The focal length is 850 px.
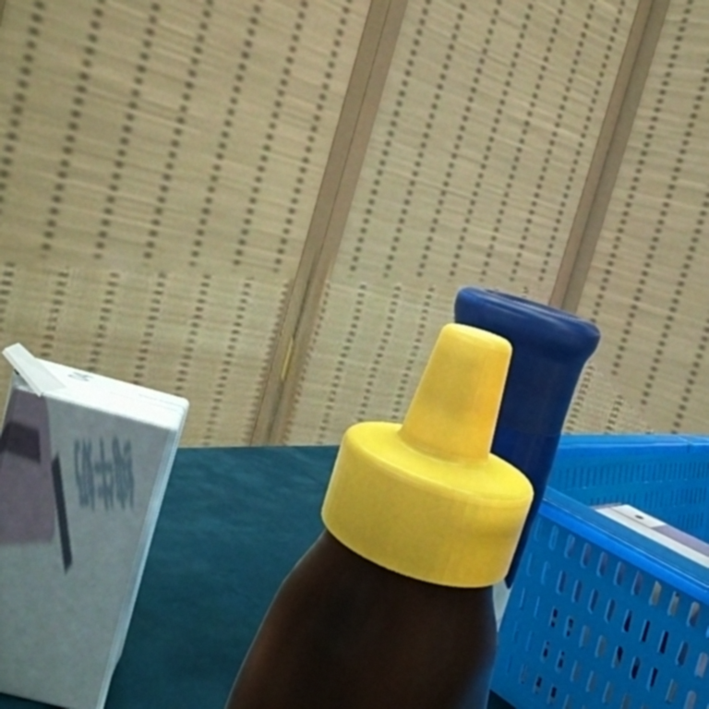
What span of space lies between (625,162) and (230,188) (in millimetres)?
679

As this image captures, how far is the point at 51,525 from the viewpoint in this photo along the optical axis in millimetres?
282

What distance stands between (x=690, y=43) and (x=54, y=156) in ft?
3.187

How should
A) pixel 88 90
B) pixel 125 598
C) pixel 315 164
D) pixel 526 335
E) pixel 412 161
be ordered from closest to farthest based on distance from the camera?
pixel 526 335, pixel 125 598, pixel 88 90, pixel 315 164, pixel 412 161

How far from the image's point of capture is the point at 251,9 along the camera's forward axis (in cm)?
102.9

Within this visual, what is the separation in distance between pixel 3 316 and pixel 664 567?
0.857 m

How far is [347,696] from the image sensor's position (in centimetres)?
15.5

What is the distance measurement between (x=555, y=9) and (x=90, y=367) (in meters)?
0.852

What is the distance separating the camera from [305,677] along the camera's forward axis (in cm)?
15.9

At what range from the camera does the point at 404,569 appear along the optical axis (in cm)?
15.6

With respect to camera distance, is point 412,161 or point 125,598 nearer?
point 125,598

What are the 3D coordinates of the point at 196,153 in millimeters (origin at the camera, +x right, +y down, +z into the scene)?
(-194, -246, 1046)

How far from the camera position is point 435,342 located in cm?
134.4

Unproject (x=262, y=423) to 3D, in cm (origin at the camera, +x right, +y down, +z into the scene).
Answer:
(-13.1, 9.8, 122.1)

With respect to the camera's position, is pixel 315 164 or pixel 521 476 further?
pixel 315 164

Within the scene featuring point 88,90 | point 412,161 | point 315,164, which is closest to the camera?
point 88,90

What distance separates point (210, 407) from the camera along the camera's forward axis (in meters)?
1.167

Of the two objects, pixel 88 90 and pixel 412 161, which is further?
pixel 412 161

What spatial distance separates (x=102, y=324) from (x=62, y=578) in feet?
2.612

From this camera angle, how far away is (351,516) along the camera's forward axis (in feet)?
0.528

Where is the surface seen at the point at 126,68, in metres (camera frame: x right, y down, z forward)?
(-0.259, -0.324, 0.968)

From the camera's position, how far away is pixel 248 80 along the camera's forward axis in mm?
1055

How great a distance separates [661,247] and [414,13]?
536mm
